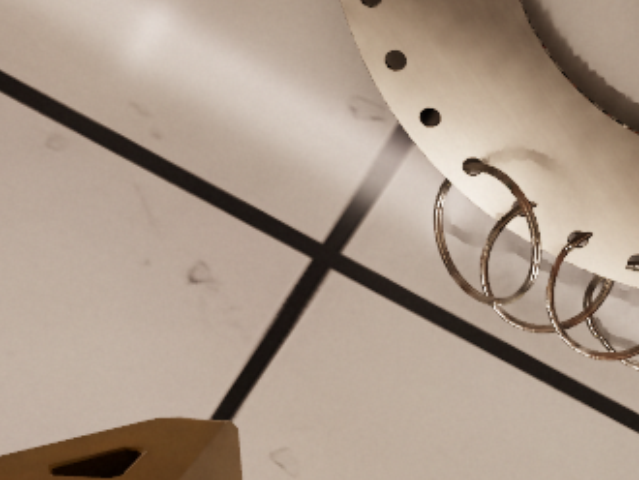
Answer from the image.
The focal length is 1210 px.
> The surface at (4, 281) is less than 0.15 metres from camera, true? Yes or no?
no
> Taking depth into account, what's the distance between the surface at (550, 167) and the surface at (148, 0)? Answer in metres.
The surface at (550, 167) and the surface at (148, 0) are 0.072 metres apart.
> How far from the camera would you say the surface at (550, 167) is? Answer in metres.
From where the picture was taken, the surface at (550, 167) is about 0.199 metres away.
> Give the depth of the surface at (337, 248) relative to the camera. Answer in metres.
Seen from the camera, the surface at (337, 248) lies at a depth of 0.222 metres.
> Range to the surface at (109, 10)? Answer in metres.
The surface at (109, 10) appears at a camera distance of 0.206 metres.
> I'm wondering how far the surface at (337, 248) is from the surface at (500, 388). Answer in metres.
The surface at (500, 388) and the surface at (337, 248) sit about 0.043 metres from each other.
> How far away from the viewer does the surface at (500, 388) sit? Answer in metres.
The depth of the surface at (500, 388) is 0.232 metres.
